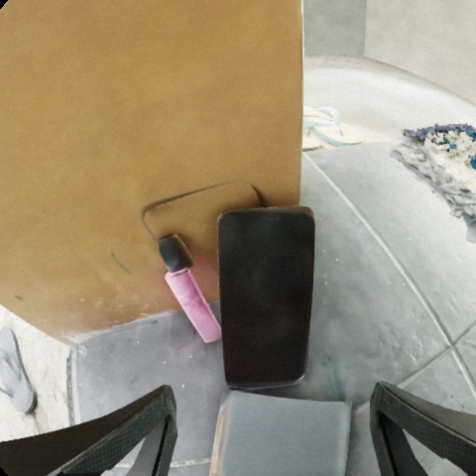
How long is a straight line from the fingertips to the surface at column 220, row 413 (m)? 0.117 m
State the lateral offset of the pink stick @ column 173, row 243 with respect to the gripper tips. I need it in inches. 2.5 in left
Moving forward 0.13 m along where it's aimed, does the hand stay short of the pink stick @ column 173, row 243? no
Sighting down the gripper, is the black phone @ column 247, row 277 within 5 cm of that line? yes
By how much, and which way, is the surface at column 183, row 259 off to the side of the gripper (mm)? 59 mm left
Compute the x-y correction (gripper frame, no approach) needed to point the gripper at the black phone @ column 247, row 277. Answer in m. 0.014 m left / 0.023 m up
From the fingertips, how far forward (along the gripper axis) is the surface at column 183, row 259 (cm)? 9.4 cm
